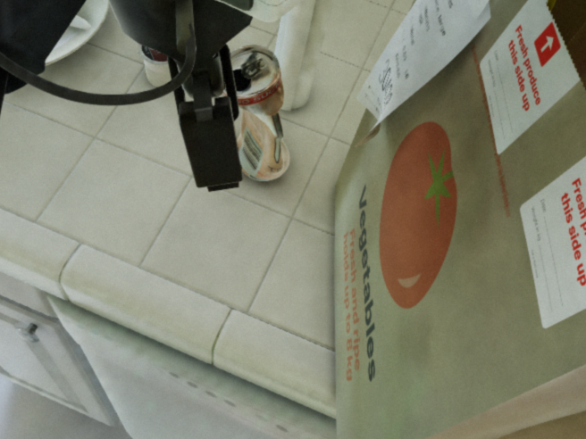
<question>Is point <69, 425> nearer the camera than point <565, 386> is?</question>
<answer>No</answer>
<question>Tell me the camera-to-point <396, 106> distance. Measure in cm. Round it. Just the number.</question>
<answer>43</answer>
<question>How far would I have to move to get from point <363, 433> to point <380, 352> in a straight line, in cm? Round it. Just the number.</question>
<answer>7</answer>
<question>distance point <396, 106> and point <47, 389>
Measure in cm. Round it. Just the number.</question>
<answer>104</answer>
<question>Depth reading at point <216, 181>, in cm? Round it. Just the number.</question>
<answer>37</answer>
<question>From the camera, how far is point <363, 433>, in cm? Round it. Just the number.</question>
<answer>47</answer>
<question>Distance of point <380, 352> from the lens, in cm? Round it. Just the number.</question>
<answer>46</answer>
